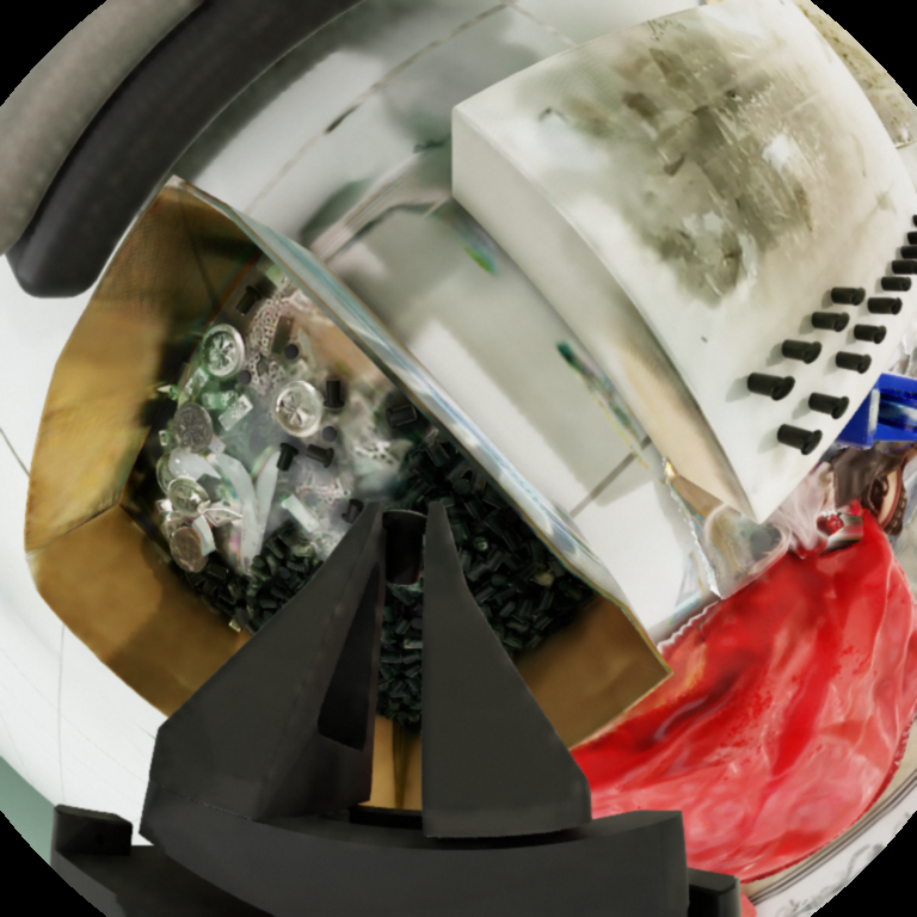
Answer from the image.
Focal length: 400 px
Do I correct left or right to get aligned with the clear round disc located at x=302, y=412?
left
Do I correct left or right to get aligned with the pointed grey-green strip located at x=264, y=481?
left
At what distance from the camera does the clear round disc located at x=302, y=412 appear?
23.6 cm
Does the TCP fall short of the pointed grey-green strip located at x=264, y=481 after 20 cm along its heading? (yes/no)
no
